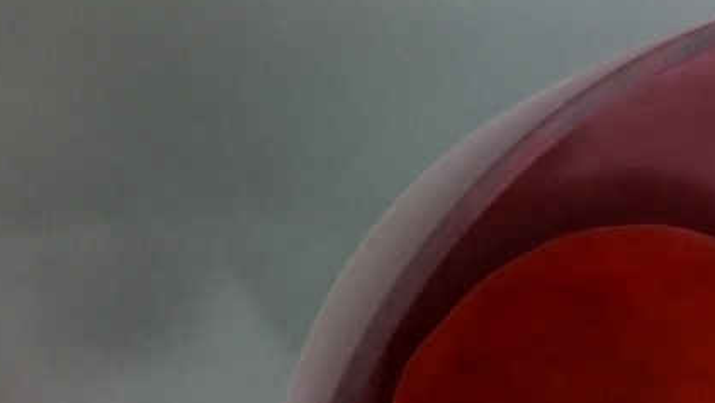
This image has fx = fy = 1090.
Prompt: Of the point at <364, 351> and the point at <189, 318>, which is a longer way from the camera?
Response: The point at <189, 318>

Prompt: Let me check the distance from the point at <106, 194> to the point at <152, 393>.
Response: 51 mm

Prompt: Please tell me the depth of the point at <152, 393> as seen from the camera.
Response: 265 mm

Prompt: What distance separates the point at <75, 337> from the camera?
Response: 258 mm

